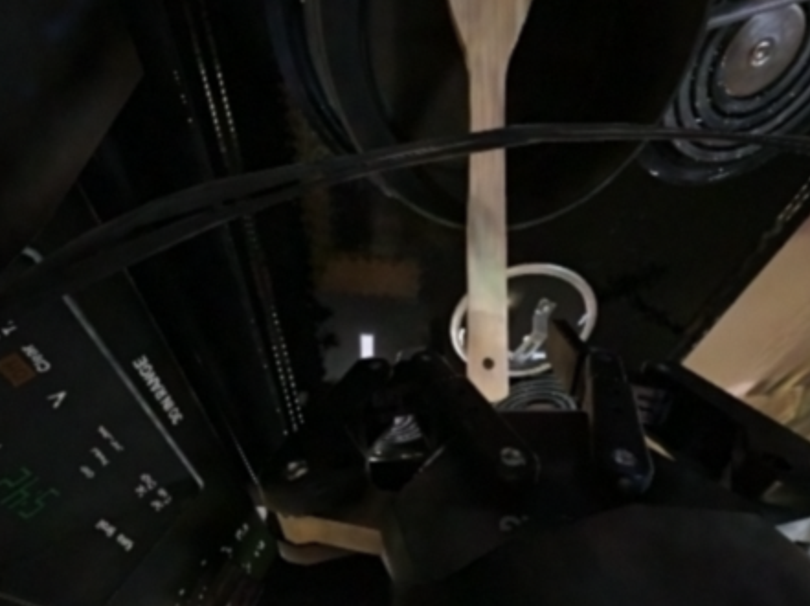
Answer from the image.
Relative to the TCP, is the stove burner coil near x=750, y=54 off to the right?
1) No
2) Yes
=> 2
In the hand cam, gripper up or down to aim squarely at the stove burner coil near x=750, y=54?
1) up
2) down
=> 1
Looking down the gripper's axis, how far ahead of the tips is the stove burner coil near x=750, y=54?
1) 0.077 meters
2) 0.150 meters
3) 0.565 meters
4) 0.291 meters
=> 2
